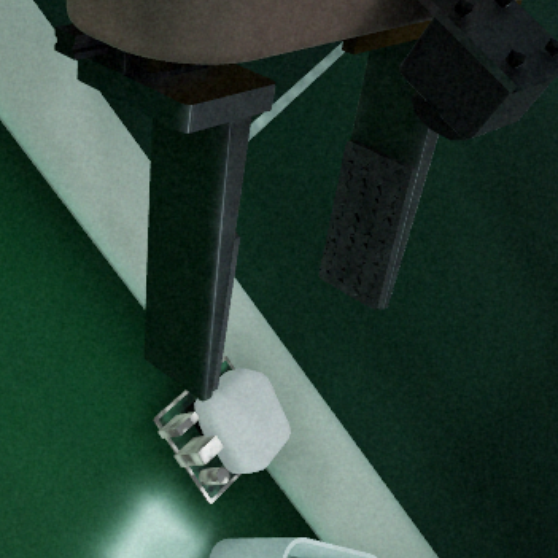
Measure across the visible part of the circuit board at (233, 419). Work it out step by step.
Actual size ≈ 4.2 cm
Edge pixels: (178, 461), (273, 390)
Size in the image = √((273 - 178)² + (461 - 390)²) = 119 px
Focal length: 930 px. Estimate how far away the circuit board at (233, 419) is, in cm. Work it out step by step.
Distance from the camera = focal length · actual size / size in the image = 930 · 4.2 / 119 = 32.8 cm
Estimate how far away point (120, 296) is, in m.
0.33
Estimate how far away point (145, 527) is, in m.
0.32
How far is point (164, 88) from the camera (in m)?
0.19
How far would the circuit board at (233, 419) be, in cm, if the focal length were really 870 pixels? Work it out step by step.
Distance from the camera = focal length · actual size / size in the image = 870 · 4.2 / 119 = 30.7 cm
